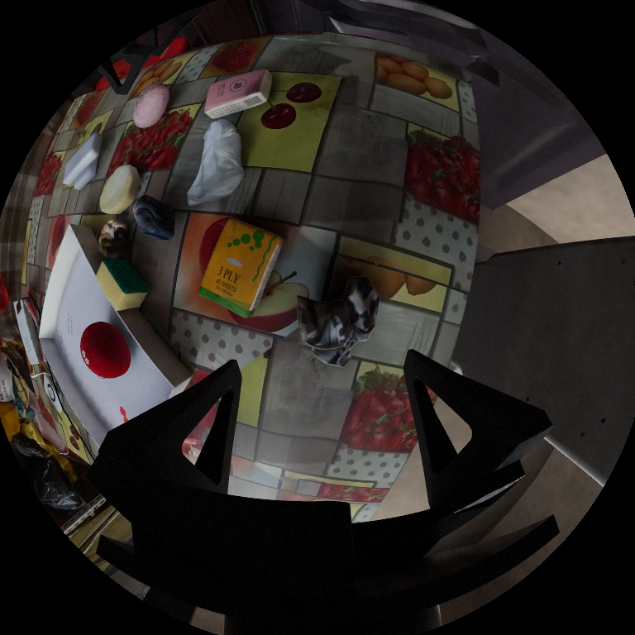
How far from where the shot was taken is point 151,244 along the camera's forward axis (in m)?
0.205

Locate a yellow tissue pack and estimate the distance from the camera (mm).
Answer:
[234,269], 181 mm

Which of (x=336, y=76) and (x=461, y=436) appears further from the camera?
(x=461, y=436)

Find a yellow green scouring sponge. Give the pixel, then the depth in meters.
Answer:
[112, 271], 0.168 meters

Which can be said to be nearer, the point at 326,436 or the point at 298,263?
the point at 298,263

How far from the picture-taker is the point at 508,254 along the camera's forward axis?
0.687 ft

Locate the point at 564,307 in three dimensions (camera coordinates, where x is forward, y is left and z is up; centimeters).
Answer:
(12.0, -22.4, 0.9)

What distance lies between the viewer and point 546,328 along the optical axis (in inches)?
5.52

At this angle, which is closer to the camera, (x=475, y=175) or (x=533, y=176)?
(x=475, y=175)

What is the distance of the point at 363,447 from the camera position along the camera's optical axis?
22.6cm

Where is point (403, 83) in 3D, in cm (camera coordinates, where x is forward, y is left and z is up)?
(16.7, -11.0, 29.9)

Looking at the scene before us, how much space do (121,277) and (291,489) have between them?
321 millimetres

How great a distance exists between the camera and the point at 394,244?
197 mm

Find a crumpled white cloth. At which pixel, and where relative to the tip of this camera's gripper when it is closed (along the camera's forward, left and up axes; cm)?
(228,171), offset (6.3, 8.8, 16.4)

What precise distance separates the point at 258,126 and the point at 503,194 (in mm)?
1095

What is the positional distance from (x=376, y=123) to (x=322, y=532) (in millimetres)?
297

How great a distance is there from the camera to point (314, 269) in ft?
0.667

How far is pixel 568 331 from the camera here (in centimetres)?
11.3

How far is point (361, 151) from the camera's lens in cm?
18.5

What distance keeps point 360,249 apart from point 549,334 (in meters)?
0.204
